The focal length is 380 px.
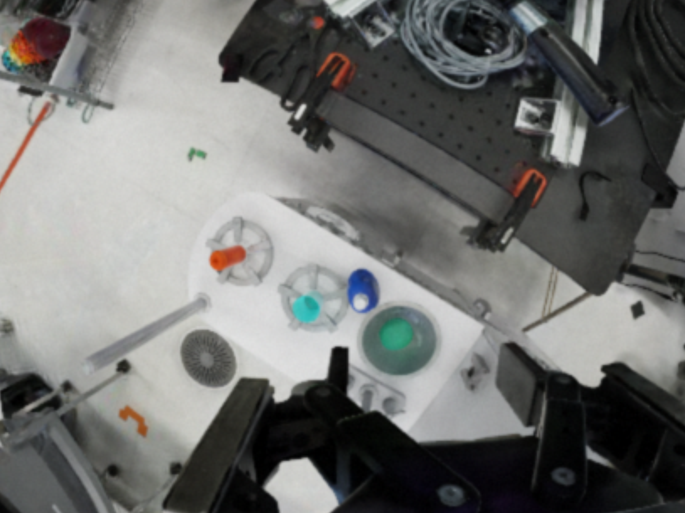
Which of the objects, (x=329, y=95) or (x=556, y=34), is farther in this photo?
(x=329, y=95)

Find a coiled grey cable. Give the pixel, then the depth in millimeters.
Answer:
(455, 54), 372 millimeters

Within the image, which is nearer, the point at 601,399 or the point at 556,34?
the point at 601,399

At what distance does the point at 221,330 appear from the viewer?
30.12 inches

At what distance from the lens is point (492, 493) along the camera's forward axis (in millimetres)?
67

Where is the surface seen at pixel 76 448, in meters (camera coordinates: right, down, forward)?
(-0.886, 0.640, 0.945)

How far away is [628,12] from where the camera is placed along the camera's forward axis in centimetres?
34.9

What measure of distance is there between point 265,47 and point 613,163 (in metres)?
0.471

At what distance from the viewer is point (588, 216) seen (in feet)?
1.334

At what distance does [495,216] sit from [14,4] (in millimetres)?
1900

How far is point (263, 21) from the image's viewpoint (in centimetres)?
42.8

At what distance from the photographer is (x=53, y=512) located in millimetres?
743

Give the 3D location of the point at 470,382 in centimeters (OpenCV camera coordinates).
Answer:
(20.8, 20.5, 57.4)

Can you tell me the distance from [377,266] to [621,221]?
42.9 cm

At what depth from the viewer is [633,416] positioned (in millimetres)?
95

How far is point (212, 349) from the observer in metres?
1.264

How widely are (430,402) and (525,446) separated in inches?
27.71

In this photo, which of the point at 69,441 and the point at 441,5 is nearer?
the point at 441,5
